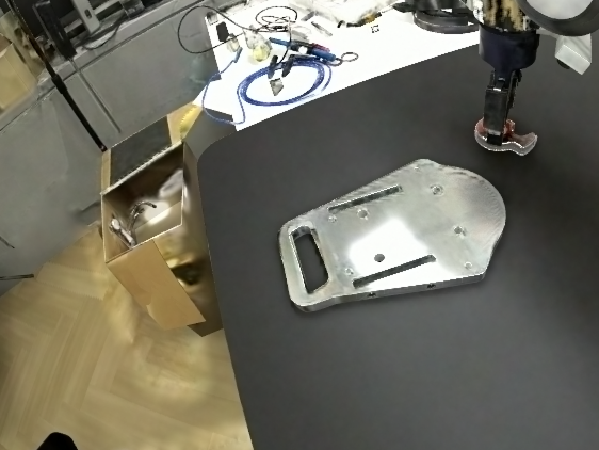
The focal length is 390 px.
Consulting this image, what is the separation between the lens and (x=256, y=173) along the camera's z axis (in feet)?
2.02

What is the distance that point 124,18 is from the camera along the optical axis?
1405 millimetres

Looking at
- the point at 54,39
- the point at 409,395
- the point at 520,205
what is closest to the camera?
the point at 409,395

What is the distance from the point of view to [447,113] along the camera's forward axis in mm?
580

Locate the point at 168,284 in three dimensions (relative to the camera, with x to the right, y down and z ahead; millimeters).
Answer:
(-314, 142, 898)

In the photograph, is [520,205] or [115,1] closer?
[520,205]

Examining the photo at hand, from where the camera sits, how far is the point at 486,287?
40.1cm

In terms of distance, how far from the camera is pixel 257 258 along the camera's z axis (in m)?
0.52

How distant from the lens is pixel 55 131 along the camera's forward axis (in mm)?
1436

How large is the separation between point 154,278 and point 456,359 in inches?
29.20

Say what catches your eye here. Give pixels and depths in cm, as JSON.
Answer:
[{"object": "silver metal plate", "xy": [439, 220], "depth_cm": 45.0}]

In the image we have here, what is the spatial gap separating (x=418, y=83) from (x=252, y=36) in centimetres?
41.5

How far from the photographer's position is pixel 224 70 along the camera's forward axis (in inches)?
34.55

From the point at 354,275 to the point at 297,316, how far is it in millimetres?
82

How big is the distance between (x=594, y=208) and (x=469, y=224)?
0.604 ft

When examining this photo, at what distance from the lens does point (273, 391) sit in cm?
40.4

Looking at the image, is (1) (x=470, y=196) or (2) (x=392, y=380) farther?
(1) (x=470, y=196)

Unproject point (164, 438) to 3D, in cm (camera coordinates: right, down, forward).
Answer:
(-45.7, 70.8, 111.8)
